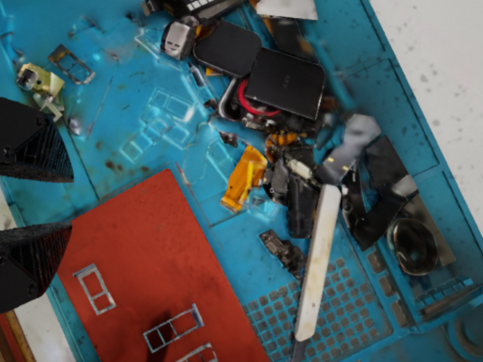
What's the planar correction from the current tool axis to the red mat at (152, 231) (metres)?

0.041 meters right and 0.021 meters down

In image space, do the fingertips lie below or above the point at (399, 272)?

above

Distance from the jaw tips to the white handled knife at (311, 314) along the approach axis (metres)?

0.061 meters

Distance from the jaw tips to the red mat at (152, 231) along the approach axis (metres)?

0.047 meters

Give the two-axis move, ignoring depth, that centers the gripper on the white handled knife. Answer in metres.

0.150 meters right and 0.078 meters down

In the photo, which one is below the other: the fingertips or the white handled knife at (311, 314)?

the white handled knife at (311, 314)

